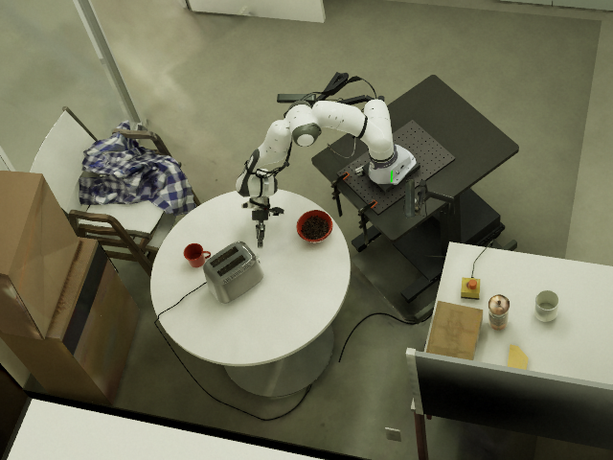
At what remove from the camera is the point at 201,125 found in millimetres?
6159

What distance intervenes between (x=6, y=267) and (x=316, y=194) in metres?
2.062

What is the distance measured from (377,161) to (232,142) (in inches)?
67.53

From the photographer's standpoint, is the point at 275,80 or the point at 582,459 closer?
the point at 582,459

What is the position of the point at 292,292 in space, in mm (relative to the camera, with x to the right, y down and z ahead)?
(-62, 279, 4603)

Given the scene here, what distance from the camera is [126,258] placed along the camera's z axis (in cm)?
526.2

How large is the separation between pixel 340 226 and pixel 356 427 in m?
1.164

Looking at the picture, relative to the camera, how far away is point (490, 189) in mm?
5642

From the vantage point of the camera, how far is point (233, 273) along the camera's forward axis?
4476 millimetres

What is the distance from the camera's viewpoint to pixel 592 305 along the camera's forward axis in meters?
4.377

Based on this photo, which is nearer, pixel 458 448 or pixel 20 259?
pixel 20 259

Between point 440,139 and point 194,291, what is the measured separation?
1.332 m

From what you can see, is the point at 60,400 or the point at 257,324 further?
the point at 60,400

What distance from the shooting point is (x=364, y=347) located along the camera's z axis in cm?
523.9

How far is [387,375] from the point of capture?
5.141m

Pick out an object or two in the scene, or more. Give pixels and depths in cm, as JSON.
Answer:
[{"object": "red bowl", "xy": [329, 219], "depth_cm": 471.4}, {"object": "white cup", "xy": [549, 297], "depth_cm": 436.3}, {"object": "jar", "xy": [501, 321], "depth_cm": 429.9}, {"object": "silver toaster", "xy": [229, 267], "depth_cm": 453.5}]

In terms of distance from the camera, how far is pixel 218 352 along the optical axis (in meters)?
4.495

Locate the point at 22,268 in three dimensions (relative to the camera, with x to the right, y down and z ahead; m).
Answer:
(-1.188, 0.162, 4.325)
